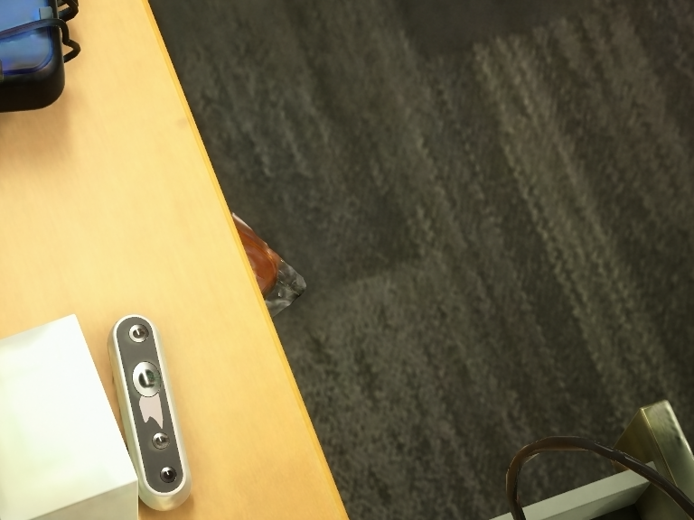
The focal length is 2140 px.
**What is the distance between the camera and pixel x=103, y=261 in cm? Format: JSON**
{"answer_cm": 98}

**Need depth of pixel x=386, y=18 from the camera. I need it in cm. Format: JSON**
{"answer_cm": 213}

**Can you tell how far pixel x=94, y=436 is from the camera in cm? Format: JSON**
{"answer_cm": 82}

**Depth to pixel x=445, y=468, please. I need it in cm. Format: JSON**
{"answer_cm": 196}

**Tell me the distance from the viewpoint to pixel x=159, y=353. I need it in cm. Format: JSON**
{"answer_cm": 94}

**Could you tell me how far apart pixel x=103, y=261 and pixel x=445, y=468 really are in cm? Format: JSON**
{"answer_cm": 102}

